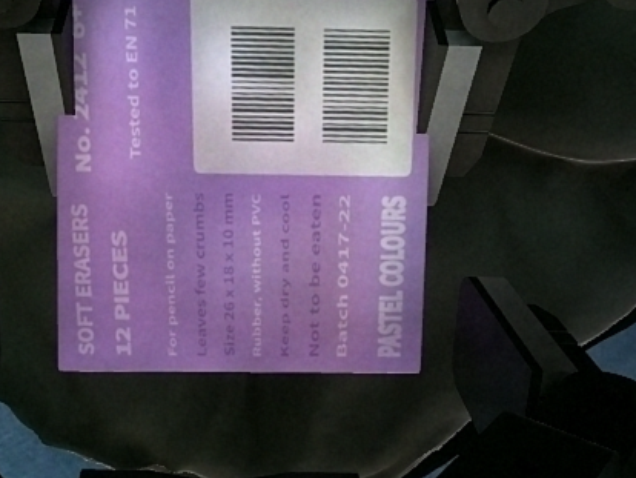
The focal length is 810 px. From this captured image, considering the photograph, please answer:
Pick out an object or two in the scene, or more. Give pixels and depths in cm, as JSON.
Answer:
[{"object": "purple box", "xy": [255, 129], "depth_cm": 13.1}]

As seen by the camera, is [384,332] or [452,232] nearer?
[384,332]

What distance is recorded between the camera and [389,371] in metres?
0.144

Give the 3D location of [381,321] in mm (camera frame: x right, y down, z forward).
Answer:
(11, 14, 141)

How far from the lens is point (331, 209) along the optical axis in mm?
135

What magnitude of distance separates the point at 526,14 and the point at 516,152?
15.0 centimetres

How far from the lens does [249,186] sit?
0.436ft

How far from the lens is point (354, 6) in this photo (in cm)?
12.8

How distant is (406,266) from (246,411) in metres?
0.150

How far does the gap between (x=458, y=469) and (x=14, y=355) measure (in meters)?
0.226

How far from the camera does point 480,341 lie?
5.48 inches

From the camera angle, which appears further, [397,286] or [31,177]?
[31,177]

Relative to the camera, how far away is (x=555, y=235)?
25.8cm

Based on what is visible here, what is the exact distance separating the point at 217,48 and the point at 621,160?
156 mm

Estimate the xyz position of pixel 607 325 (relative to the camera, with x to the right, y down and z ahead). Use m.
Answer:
(0.088, 0.026, 0.255)

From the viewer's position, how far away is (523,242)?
26.1 centimetres

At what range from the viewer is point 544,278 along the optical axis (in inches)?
10.09
